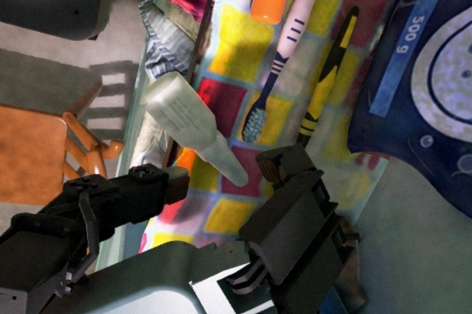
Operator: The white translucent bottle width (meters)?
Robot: 0.029 meters
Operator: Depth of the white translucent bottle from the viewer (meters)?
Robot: 0.192 meters
